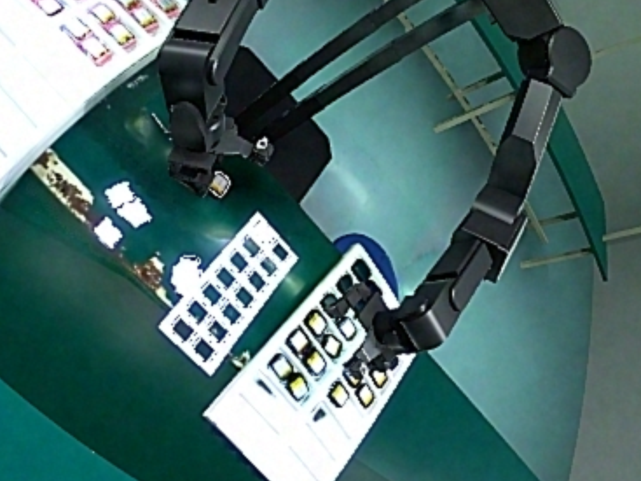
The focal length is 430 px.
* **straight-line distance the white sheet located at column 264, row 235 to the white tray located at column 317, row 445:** 40.3 centimeters.
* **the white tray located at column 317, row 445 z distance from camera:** 73.8 centimeters.
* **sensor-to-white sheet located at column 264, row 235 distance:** 77.9 centimeters.
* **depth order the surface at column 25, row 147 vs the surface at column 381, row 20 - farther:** The surface at column 381, row 20.
